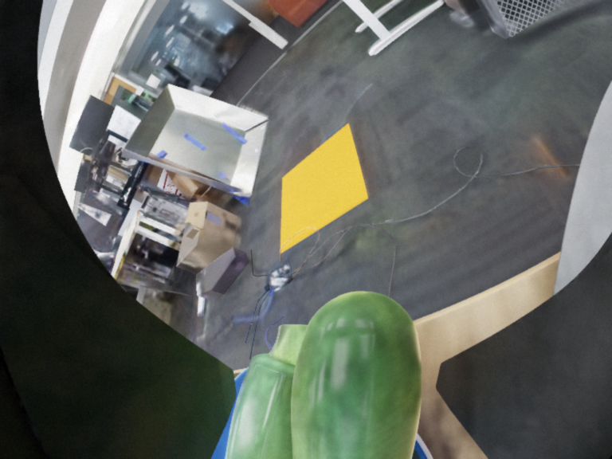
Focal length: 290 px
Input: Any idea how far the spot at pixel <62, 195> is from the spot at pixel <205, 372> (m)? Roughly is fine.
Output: roughly 0.06m
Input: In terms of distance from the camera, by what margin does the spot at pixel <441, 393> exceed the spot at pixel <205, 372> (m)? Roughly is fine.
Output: roughly 0.02m
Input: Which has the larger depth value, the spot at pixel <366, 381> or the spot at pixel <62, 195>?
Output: the spot at pixel <366, 381>
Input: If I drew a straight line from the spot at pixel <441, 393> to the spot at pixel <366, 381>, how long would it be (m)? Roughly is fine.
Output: roughly 0.04m
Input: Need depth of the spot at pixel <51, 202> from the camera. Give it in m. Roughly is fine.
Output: roughly 0.02m
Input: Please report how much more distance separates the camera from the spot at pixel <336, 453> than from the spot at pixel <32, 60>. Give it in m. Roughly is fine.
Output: roughly 0.04m
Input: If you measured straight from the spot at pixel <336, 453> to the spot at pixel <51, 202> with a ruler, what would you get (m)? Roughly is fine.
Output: roughly 0.08m
